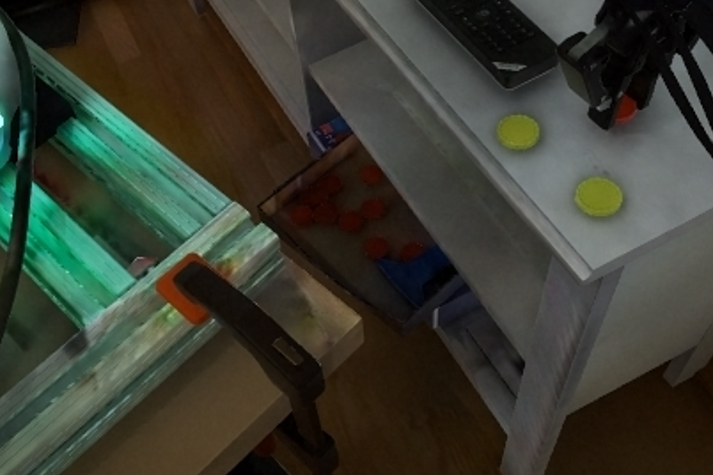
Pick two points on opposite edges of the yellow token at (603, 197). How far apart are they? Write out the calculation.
Real size ≈ 3.1 cm
Edge pixels: (576, 191), (620, 202)
Size in the image = √((620 - 576)² + (202 - 191)²) = 45 px
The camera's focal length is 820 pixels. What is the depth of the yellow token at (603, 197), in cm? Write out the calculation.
Distance from the camera = focal length × real size / size in the image = 820 × 3.1 / 45 = 56.5 cm
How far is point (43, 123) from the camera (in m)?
0.519
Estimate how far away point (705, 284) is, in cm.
87.2
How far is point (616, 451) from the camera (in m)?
1.123
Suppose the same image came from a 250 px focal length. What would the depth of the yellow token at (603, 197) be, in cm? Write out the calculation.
Distance from the camera = focal length × real size / size in the image = 250 × 3.1 / 45 = 17.2 cm
